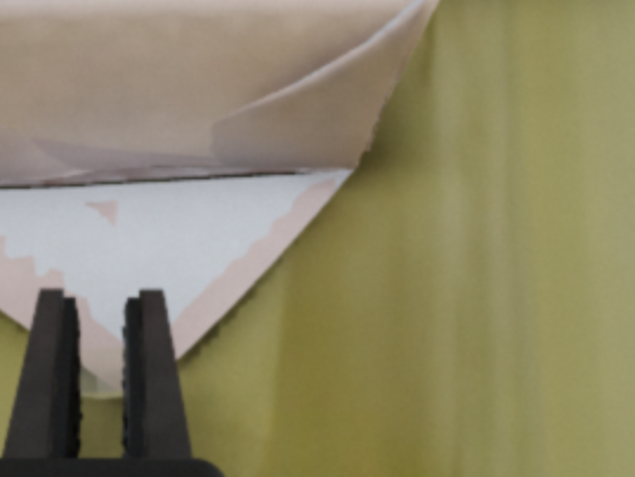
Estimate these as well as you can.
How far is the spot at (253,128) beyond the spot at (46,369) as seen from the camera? Relative to the spot at (46,369), the spot at (253,128) is further back by 7.3 cm.
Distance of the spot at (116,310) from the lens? The z-distance from the camera to the spot at (116,310) is 20.1 cm.
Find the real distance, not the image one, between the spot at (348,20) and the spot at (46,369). Straight-line distance, the spot at (348,20) to the spot at (46,369): 9.0 cm.
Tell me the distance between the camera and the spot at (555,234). From the lens, the spot at (555,234) is about 23.9 cm away.
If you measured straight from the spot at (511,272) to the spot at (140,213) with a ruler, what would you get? From the spot at (511,272) to the spot at (140,213) it is 8.4 cm.
